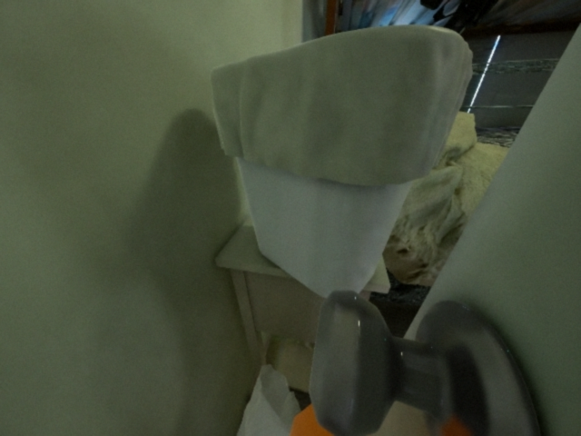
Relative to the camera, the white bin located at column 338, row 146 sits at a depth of 14.6 cm.
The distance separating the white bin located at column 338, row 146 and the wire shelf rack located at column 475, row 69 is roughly 154.5 cm.
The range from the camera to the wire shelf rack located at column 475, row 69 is 106.0 cm.
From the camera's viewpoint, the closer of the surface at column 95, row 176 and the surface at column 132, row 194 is the surface at column 95, row 176.
